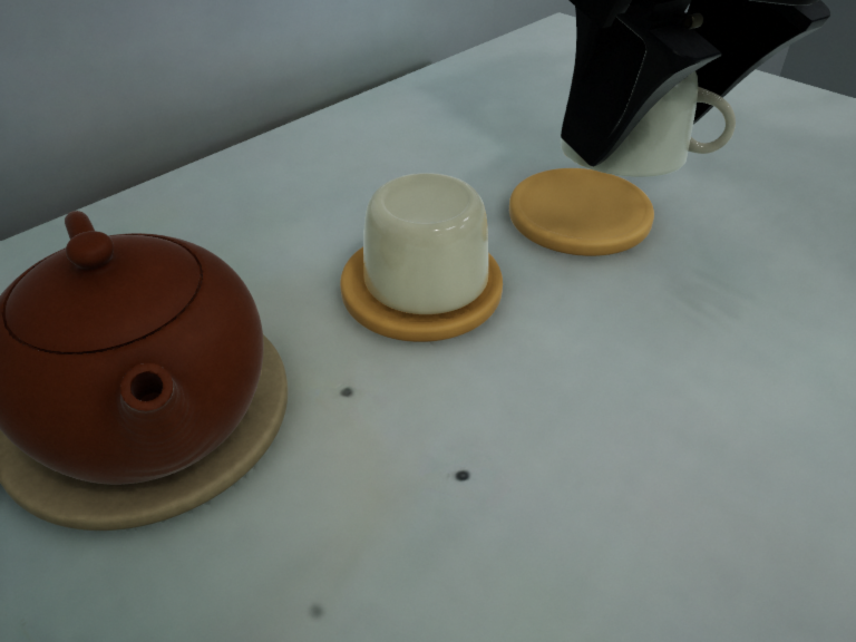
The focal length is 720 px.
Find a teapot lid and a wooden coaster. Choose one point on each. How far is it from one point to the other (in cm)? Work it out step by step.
Teapot lid: pixel (56, 311), depth ≈ 20.7 cm
Wooden coaster: pixel (548, 200), depth ≈ 37.3 cm
Offset across the image ≈ 18.0 cm
Depth offset = 37.3 - 20.7 = 16.6 cm
Total distance = √(offset across the image² + depth offset²) = √(18.0² + 16.6²) = 24.5 cm
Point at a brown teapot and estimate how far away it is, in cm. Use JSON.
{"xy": [100, 417], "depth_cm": 20.2}
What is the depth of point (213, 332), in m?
0.218
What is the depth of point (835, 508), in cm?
24.1
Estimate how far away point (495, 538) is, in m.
0.233
